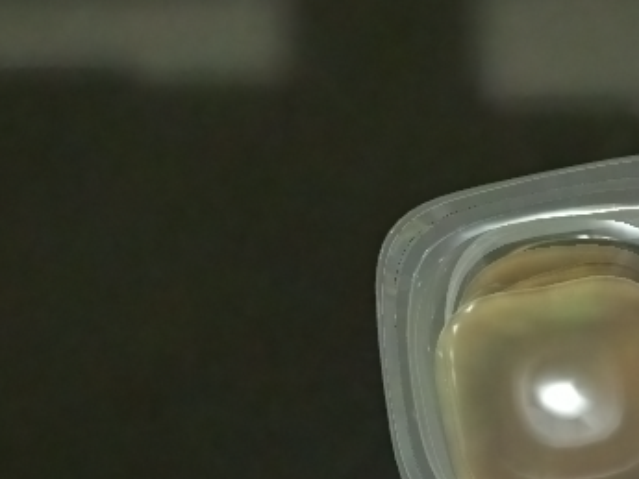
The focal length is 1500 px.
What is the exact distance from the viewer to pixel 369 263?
175 millimetres

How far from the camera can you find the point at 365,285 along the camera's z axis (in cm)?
17.5

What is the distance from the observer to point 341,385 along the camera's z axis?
0.573 ft

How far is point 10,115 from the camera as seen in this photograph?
0.591ft

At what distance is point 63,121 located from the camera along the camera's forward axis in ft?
0.589

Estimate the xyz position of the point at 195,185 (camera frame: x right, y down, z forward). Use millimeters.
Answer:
(-15, -6, 177)

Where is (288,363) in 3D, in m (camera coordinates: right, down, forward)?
(-0.004, 0.014, 0.175)

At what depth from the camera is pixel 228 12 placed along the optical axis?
0.178m

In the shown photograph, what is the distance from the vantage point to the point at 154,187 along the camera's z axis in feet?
0.584

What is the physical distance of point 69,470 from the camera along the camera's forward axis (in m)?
0.178

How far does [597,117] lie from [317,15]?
35mm

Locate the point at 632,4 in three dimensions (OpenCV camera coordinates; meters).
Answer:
(0.036, -0.027, 0.172)

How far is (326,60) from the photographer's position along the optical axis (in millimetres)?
176
